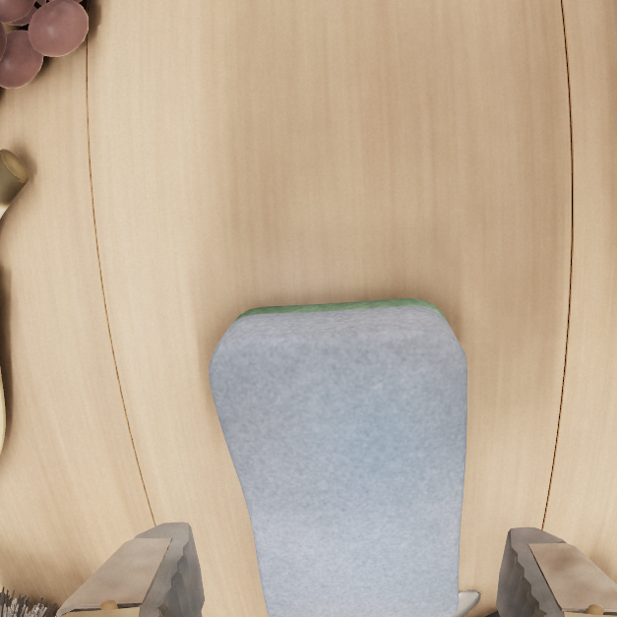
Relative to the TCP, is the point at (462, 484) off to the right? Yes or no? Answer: Yes
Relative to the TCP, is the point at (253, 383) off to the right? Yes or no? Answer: No
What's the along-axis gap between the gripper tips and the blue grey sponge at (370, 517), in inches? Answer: 0.7 inches
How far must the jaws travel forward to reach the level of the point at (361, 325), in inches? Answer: 1.0 inches
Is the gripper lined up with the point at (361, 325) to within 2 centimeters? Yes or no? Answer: No
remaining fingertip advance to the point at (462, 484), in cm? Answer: 1.9 centimeters
